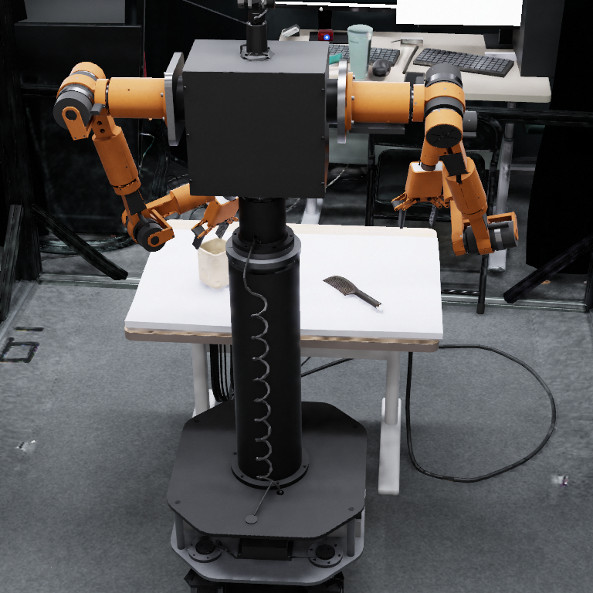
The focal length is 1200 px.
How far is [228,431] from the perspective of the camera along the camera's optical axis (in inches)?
119.57

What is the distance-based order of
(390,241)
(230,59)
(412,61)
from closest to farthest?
(230,59) → (390,241) → (412,61)

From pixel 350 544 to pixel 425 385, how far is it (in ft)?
3.691

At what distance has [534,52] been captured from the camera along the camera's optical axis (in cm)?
413.6

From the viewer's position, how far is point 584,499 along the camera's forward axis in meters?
3.400

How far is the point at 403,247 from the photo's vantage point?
132.40 inches

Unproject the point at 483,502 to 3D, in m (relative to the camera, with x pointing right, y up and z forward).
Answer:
(0.530, -0.582, 3.395)

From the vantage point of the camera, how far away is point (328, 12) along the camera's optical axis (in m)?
4.482

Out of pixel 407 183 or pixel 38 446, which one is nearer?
pixel 407 183

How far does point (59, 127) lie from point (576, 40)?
6.103 feet

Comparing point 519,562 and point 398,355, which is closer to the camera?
point 519,562

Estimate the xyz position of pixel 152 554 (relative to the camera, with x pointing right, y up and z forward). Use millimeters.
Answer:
(-388, -693, 3230)

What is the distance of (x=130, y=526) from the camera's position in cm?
332.0

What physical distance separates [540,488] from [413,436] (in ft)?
1.377

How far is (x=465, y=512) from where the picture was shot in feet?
11.024

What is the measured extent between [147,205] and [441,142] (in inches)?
29.24

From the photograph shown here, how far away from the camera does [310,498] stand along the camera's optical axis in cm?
281.7
